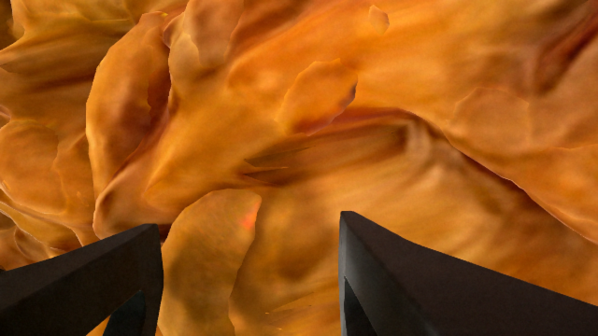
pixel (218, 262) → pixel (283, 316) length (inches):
0.7
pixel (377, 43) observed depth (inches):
4.6
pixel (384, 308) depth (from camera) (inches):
2.8
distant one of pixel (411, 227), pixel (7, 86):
pixel (7, 86)
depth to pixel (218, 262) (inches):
5.0
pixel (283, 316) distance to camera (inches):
5.0
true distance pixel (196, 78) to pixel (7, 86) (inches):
2.3
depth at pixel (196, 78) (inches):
5.0
